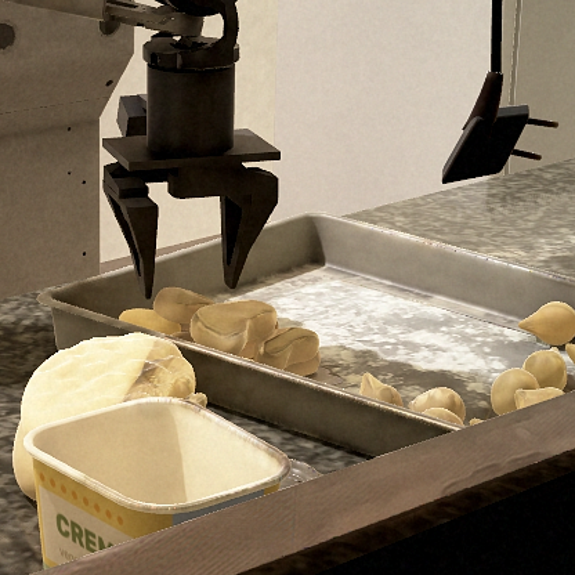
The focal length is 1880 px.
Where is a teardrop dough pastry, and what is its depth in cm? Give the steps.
Location: (552, 324)
Opposite edges: (541, 339), (562, 302)
Apparent span = sqrt((562 - 541)^2 + (339 - 302)^2) = 43 px
Real span ≈ 2.9 cm
Depth = focal length * real span / apparent span = 1880 * 2.9 / 43 = 126.8 cm
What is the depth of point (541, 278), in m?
1.335
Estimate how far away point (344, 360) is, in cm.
127.4
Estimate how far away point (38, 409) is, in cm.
107.9
